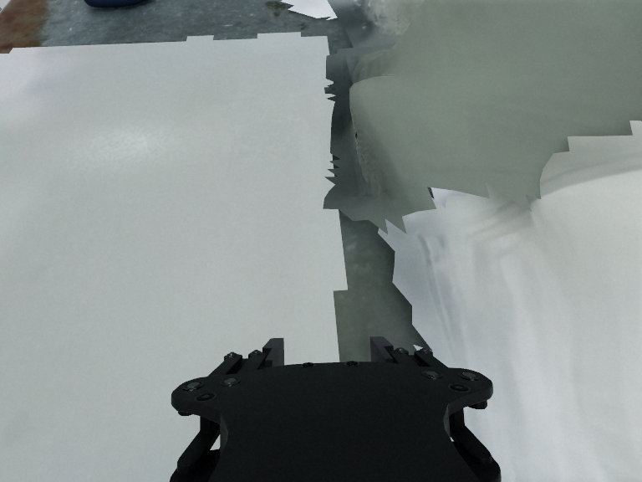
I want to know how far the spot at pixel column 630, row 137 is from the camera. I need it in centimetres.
15.9

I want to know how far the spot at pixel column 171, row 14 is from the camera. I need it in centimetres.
35.6

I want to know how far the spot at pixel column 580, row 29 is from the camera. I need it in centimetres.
17.7

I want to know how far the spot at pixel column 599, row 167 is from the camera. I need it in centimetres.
15.4

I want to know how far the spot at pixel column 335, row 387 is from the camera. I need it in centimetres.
7.7

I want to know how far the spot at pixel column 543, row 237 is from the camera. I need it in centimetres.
15.7

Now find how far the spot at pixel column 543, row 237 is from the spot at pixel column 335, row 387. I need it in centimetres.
15.2

